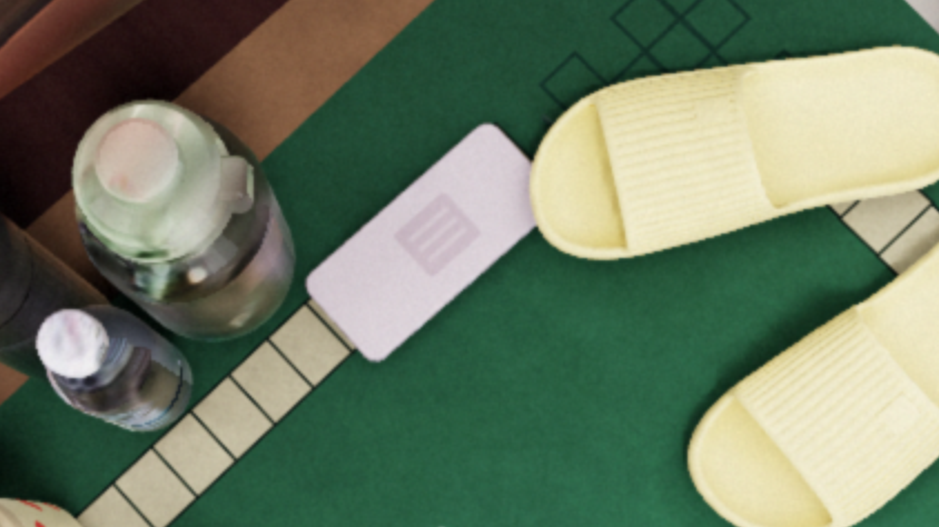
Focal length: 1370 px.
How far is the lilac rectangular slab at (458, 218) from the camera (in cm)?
82.0
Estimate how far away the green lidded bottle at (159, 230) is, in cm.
68.1
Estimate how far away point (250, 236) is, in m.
0.679
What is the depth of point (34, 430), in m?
0.837
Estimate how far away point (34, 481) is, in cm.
83.4
